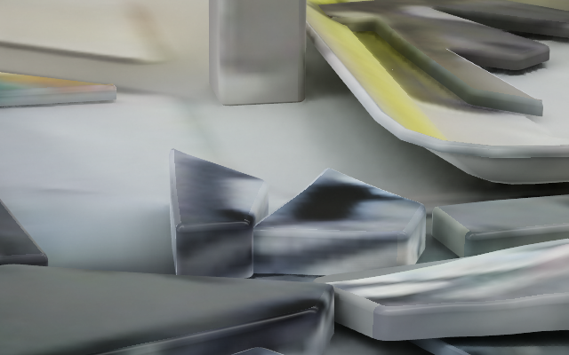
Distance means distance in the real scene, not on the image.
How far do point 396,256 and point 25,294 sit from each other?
0.100 metres

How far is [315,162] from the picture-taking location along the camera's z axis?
647mm

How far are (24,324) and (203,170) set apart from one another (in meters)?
0.106

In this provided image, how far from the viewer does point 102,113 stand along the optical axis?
0.694 metres

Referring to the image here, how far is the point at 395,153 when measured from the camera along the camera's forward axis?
657 mm

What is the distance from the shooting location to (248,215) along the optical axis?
0.556m

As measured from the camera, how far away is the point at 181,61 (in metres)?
0.753

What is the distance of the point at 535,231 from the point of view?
56.9cm

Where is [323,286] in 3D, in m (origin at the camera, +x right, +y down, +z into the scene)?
(0.009, 0.026, 0.519)

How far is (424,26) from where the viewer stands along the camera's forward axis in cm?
76.2

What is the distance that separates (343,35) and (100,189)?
0.509 feet

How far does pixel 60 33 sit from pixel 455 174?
0.206 meters

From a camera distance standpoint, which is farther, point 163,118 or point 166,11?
point 166,11

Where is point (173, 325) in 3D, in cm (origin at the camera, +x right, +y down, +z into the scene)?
(-2.5, 3.3, 49.5)

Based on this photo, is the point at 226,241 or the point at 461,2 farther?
the point at 461,2

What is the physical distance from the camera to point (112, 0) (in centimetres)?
83.5

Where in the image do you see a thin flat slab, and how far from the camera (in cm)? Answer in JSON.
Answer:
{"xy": [9, 91], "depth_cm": 69.8}

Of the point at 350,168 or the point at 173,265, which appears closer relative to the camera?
the point at 173,265
